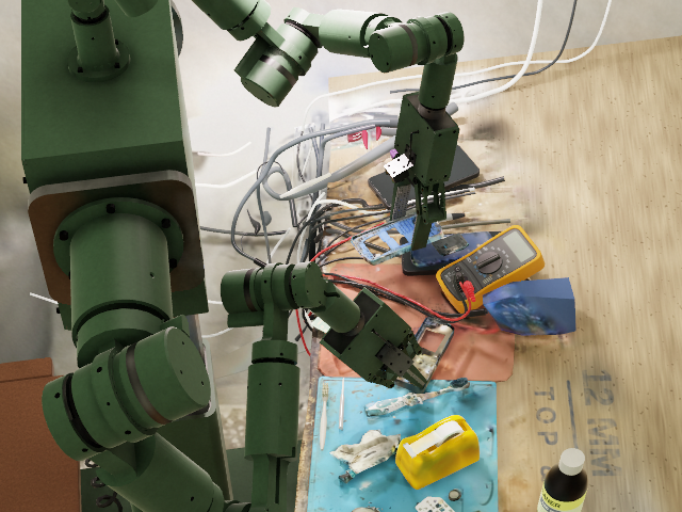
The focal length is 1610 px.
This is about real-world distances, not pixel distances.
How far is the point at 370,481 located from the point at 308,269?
1.186 ft

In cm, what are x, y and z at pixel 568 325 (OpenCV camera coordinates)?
(32.4, 9.9, 229.5)

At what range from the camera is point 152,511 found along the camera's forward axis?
5.759 ft

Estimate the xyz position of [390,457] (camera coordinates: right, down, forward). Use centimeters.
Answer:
(6.7, 27.0, 216.3)

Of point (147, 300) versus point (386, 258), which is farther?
point (386, 258)

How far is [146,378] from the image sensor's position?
1588 mm

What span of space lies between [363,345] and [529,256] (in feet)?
1.19

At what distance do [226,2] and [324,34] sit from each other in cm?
14.3

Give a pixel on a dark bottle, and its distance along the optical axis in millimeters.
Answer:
[559,479], 1983 millimeters

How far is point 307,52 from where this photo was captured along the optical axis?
2314 mm

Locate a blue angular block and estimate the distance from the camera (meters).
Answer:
(552, 316), 2.285 meters

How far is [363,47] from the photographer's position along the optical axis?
2098mm

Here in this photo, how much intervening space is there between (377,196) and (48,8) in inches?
28.62

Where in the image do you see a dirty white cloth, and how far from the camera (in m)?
(358,454), 2.152 m

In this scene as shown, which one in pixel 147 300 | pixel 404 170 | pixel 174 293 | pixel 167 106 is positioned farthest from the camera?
pixel 404 170

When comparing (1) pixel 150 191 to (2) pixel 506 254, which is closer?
(1) pixel 150 191

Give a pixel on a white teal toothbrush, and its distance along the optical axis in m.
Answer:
(456, 384), 2.228 m

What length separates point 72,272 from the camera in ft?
5.67

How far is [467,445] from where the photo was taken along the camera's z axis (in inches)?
83.71

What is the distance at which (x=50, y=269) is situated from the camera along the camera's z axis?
180.3 centimetres

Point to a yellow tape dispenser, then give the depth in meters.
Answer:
(424, 450), 2.124 meters

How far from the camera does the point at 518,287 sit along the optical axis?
2286 mm
